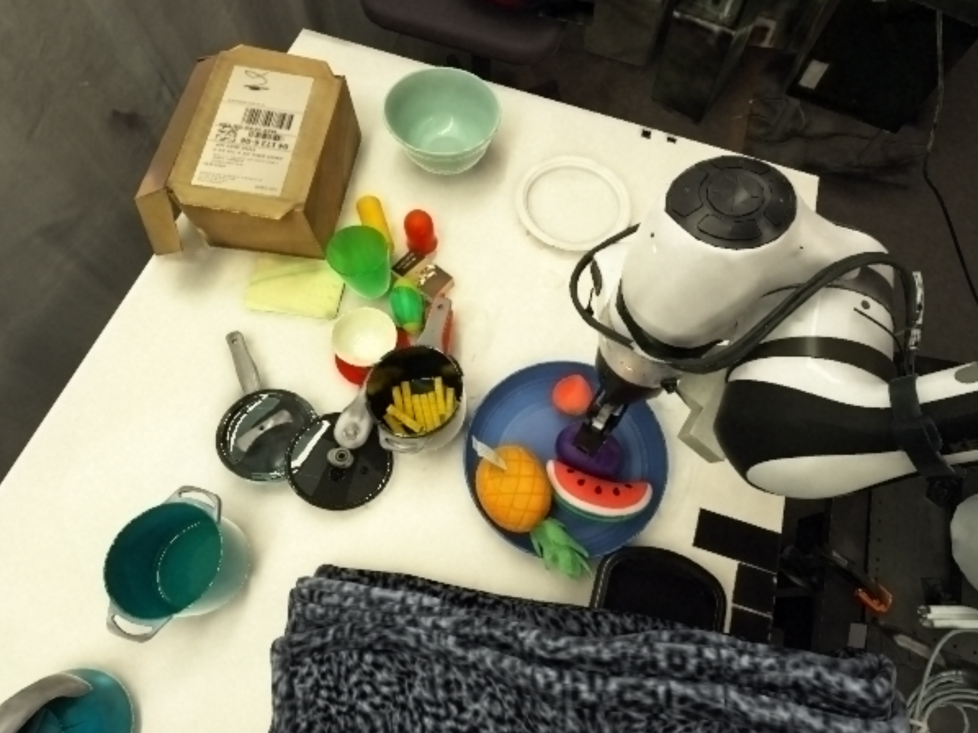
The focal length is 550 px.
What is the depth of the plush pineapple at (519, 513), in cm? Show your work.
Real size: about 6.6 cm
Edge pixels: (499, 525), (550, 497)
Apparent size = sqrt((550 - 499)^2 + (525 - 497)^2) = 58 px
Depth = focal length * real size / apparent size = 550 * 6.6 / 58 = 62.6 cm
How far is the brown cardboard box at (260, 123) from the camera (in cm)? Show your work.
Real size: about 28.2 cm
Edge pixels: (225, 248), (281, 52)
Apparent size = sqrt((281 - 225)^2 + (248 - 52)^2) = 204 px
Depth = focal length * real size / apparent size = 550 * 28.2 / 204 = 76.0 cm
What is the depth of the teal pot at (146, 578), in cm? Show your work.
Real size: about 11.9 cm
Edge pixels: (134, 518), (197, 615)
Apparent size = sqrt((197 - 134)^2 + (615 - 518)^2) = 116 px
Depth = focal length * real size / apparent size = 550 * 11.9 / 116 = 56.4 cm
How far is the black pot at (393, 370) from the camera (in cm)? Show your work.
Real size: about 11.3 cm
Edge pixels: (366, 385), (462, 370)
Apparent size = sqrt((462 - 366)^2 + (385 - 370)^2) = 97 px
Depth = focal length * real size / apparent size = 550 * 11.3 / 97 = 64.1 cm
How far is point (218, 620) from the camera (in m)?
0.609
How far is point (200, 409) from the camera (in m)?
0.693
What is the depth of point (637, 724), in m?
0.424
